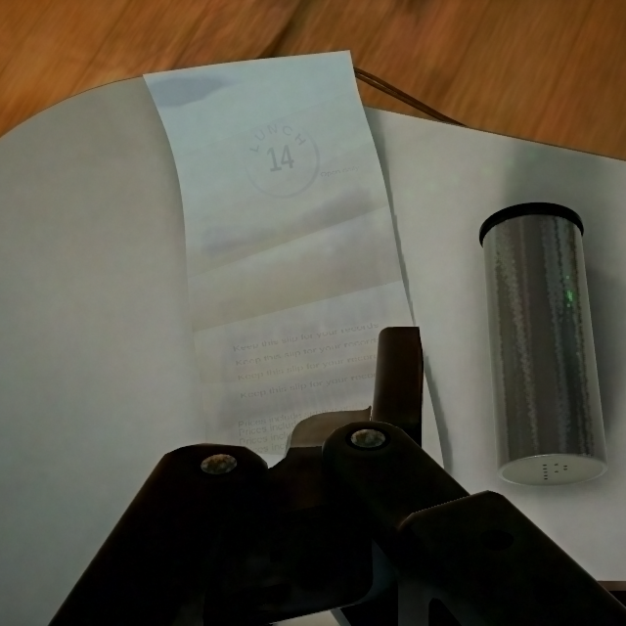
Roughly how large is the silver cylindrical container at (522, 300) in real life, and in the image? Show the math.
Actual span ≈ 8.7 cm
Opposite edges: (526, 203), (554, 486)
Span in the image = sqrt((554 - 526)^2 + (486 - 203)^2) = 284 px
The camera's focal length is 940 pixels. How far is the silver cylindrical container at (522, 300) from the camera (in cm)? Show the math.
Distance = focal length * actual span / span in the image = 940 * 8.7 / 284 = 28.8 cm
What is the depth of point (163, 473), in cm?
11.2
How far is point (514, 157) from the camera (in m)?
0.34
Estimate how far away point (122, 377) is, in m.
0.33
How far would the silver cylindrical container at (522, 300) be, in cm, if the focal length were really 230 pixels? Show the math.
Distance = focal length * actual span / span in the image = 230 * 8.7 / 284 = 7.0 cm
